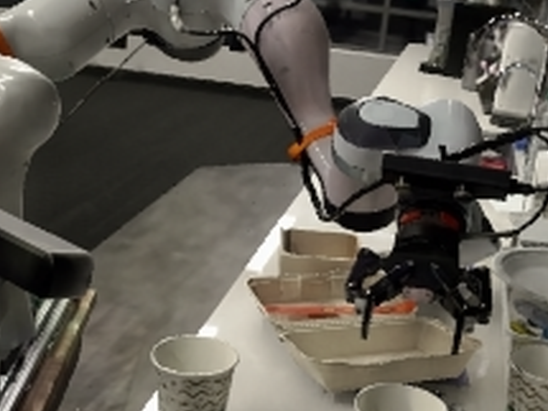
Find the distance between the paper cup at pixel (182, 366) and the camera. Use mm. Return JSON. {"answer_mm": 906}
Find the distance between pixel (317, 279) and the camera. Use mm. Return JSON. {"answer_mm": 1274}
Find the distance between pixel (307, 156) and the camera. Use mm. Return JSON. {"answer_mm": 1146}
